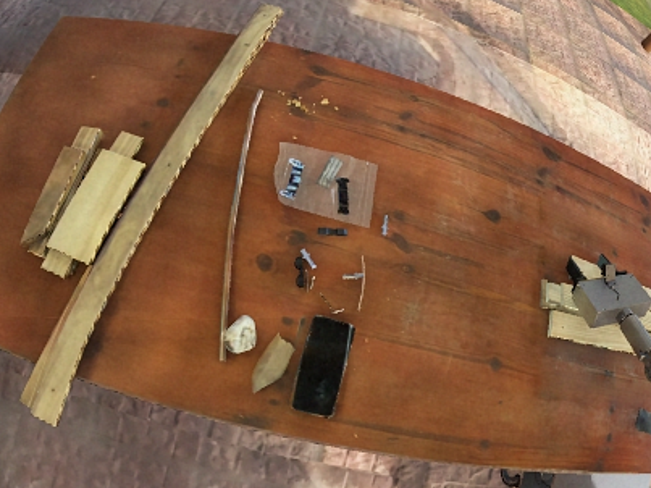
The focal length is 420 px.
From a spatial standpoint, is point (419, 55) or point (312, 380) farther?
point (419, 55)

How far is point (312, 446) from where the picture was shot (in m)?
1.294

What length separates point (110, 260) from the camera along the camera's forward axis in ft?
2.006

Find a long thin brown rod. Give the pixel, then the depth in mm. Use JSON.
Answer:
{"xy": [228, 248], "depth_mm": 666}

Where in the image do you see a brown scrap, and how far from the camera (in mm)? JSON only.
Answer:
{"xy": [275, 362], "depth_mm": 626}

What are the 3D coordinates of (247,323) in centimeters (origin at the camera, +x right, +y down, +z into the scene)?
(-11.8, 12.2, 62.5)

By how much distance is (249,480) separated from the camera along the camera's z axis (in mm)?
1219

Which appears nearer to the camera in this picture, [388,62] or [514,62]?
[388,62]

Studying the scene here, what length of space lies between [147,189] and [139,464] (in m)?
1.015

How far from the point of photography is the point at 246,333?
24.35 inches

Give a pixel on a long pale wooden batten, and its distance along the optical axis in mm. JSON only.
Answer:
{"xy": [107, 259], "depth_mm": 611}

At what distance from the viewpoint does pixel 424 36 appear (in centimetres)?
197.6

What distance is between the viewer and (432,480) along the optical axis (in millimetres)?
1323

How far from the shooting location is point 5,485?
1018mm

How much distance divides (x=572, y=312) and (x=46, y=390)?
38.59 inches

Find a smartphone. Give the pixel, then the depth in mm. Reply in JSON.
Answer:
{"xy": [317, 385], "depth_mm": 624}

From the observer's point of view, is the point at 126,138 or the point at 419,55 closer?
the point at 126,138

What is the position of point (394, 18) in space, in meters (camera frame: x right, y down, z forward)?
(0.378, -1.183, 1.982)

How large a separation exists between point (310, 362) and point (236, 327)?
0.419ft

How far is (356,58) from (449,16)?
74.6 cm

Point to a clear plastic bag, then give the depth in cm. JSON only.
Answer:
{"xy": [314, 197], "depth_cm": 72.9}

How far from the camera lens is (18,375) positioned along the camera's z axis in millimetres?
1162
